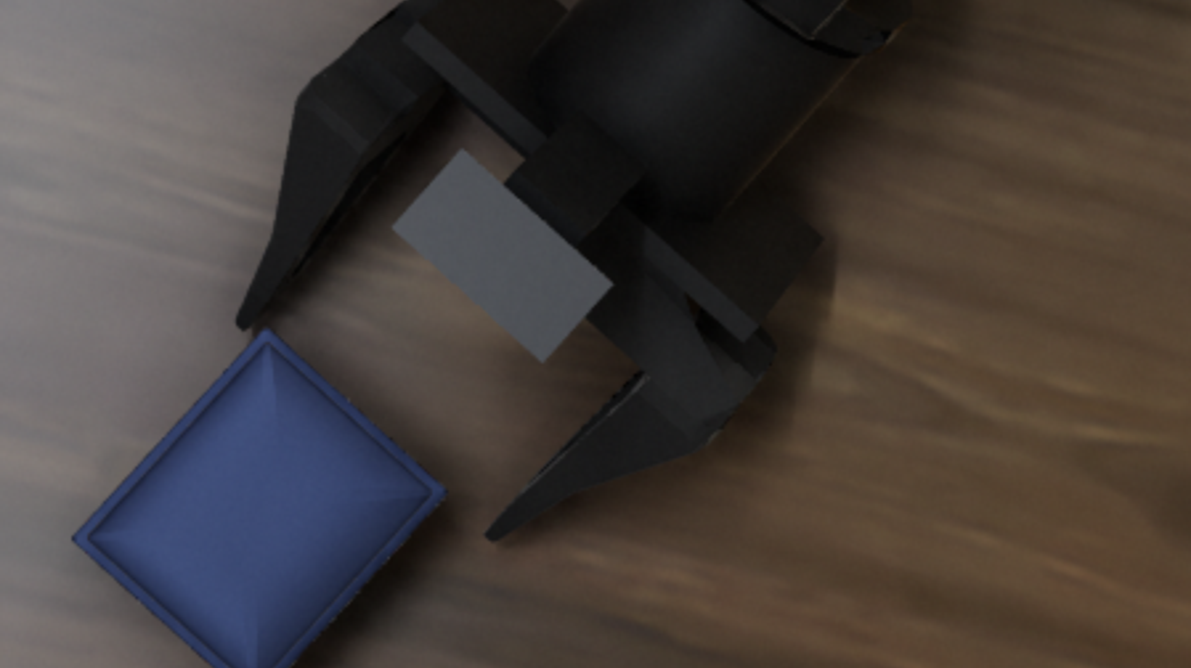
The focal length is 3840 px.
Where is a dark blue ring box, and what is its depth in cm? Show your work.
Pixel: (218, 536)
Endpoints: (162, 622), (357, 408)
Apparent size = sqrt((357 - 162)^2 + (622 - 408)^2) = 290 px
Real size ≈ 6.7 cm
Distance from the camera = focal length * real size / apparent size = 3840 * 6.7 / 290 = 88.7 cm
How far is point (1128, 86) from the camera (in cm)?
95.7
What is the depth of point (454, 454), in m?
0.939
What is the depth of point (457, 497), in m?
0.939
